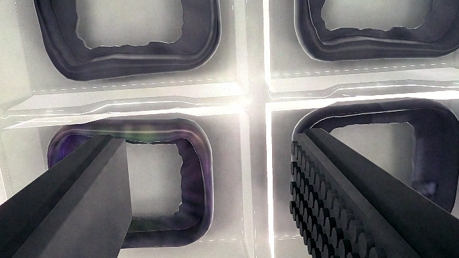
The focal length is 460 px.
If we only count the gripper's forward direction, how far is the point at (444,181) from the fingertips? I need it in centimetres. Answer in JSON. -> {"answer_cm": 4.6}
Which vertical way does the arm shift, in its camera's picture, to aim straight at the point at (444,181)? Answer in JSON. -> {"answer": "down"}
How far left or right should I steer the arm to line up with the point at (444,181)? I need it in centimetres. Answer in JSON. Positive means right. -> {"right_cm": 8.1}
